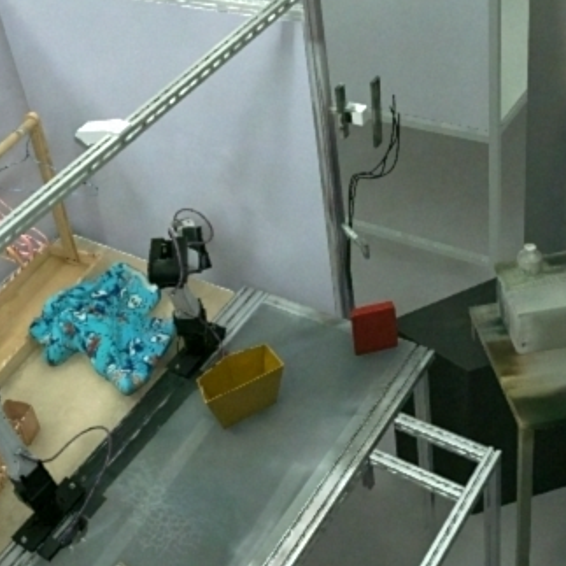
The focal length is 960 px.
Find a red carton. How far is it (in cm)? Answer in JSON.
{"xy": [381, 333], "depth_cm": 250.2}
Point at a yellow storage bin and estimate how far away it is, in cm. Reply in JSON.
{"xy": [235, 391], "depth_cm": 235.5}
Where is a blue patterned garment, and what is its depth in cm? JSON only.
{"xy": [116, 297], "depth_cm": 288.1}
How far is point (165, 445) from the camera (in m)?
2.419
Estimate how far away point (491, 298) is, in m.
2.783
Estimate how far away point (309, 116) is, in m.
2.308
